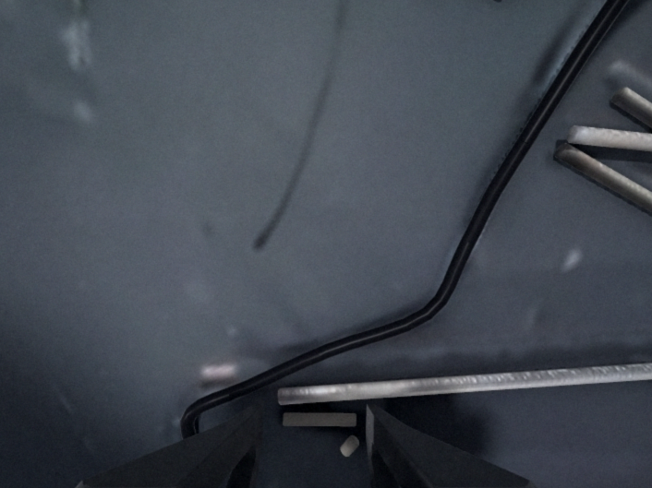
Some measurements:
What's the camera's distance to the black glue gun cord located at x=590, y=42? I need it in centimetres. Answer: 11 cm
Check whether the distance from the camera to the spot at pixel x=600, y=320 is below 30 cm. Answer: yes
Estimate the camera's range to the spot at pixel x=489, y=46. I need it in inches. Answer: 5 in
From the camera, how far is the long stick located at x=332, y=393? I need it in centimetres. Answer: 14 cm
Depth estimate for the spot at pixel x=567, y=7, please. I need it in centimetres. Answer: 12 cm
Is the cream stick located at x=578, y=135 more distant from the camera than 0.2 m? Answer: no
